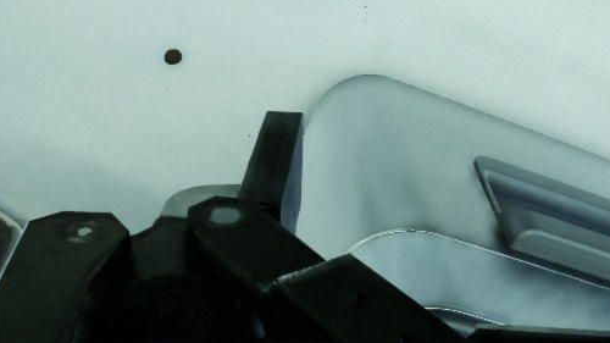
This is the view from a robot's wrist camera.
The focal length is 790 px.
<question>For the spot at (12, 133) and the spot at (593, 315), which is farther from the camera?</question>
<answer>spot at (12, 133)</answer>
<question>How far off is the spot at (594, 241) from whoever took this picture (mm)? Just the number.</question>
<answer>315</answer>
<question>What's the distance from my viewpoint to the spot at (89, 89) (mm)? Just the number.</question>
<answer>445</answer>
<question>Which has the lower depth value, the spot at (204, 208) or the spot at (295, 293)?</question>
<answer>spot at (295, 293)</answer>
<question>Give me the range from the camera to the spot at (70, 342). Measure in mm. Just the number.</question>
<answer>89</answer>
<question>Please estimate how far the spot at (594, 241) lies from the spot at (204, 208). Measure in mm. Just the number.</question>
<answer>242</answer>
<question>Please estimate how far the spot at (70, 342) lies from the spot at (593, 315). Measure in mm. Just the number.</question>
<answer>238</answer>
